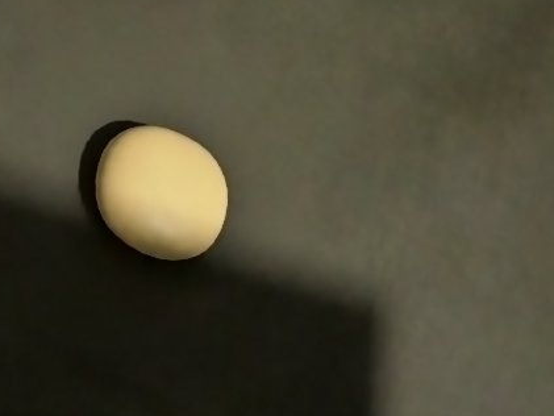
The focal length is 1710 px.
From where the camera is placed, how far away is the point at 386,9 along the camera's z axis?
0.347 meters

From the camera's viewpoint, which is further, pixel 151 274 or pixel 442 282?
pixel 442 282

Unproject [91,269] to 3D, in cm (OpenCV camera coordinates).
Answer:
(-3.3, 1.1, 30.5)

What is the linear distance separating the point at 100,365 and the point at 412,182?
79mm

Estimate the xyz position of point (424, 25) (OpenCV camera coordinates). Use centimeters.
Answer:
(3.0, -3.7, 35.1)

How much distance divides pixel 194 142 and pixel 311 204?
0.033 m

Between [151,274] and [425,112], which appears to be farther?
[425,112]

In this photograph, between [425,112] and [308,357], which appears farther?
[425,112]

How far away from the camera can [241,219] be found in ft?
1.057

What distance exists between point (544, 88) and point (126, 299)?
11.0 centimetres

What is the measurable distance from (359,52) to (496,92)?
0.034m

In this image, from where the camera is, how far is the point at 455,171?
1.148ft

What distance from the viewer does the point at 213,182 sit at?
0.307 metres

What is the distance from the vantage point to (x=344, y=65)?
1.114 ft

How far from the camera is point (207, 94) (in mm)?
323

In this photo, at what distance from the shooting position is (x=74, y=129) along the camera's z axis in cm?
30.7

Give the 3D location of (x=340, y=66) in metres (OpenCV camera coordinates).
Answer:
(0.013, -0.028, 0.339)

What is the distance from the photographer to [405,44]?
0.348 m

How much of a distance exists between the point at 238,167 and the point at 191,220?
24mm

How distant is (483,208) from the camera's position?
0.352 meters

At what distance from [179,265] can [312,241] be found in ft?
0.097
